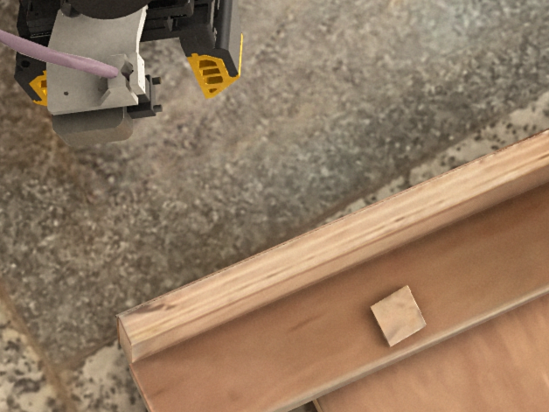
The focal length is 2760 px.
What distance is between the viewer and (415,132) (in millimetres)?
1842

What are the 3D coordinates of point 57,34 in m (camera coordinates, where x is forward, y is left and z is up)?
(1.565, 0.123, 0.097)

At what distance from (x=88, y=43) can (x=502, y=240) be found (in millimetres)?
355

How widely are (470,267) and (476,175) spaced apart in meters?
0.067

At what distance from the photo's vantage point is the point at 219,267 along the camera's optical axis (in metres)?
1.813

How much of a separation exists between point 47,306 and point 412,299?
0.785ft

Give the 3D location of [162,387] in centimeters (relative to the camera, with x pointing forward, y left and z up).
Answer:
(174.7, 7.1, -11.4)

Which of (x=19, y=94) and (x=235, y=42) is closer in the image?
(x=235, y=42)

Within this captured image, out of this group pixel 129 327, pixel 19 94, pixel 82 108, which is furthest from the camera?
pixel 19 94

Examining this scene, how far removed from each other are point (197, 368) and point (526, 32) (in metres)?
0.330

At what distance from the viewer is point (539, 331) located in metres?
1.784

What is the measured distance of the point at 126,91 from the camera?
1.523m

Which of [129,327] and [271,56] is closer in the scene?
[129,327]

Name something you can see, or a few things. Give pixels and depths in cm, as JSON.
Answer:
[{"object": "small wood offcut", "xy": [393, 317], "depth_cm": 175.9}]

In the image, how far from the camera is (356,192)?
183.0 centimetres

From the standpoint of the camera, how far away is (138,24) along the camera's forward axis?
155.6 cm

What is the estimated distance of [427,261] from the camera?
177.4 cm

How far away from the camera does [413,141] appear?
72.45 inches
